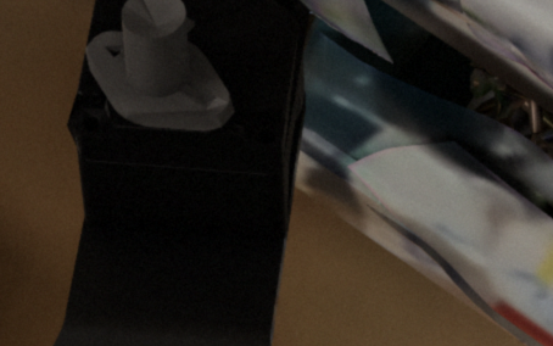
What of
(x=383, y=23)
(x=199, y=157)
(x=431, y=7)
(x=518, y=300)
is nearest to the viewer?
(x=199, y=157)

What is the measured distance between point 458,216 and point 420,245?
0.013 meters

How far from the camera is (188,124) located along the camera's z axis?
1.198 feet

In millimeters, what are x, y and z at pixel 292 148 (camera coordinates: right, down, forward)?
(2, -3, 390)

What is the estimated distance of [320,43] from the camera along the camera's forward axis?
0.593m

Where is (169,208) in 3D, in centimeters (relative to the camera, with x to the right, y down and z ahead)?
(-1.3, 0.4, 37.8)

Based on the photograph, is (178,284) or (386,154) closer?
(178,284)

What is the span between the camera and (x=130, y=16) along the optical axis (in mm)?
360

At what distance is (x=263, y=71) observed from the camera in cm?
37.1

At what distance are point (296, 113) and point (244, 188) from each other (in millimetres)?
21

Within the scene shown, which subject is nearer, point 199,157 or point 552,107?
point 199,157

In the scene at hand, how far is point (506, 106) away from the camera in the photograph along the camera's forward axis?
611 mm

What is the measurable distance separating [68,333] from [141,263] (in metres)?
0.013

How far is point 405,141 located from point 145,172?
0.224 m

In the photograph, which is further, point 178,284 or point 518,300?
point 518,300

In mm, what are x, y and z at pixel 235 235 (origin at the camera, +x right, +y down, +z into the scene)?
(-5, 8, 380)

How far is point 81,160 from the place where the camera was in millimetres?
373

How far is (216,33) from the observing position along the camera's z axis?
1.231ft

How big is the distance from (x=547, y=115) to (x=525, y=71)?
0.397ft

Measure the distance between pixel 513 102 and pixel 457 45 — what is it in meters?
0.110

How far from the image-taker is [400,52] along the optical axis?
2.137 ft

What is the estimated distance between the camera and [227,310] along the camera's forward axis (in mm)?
374

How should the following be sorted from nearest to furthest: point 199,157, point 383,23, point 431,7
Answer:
point 199,157 → point 431,7 → point 383,23
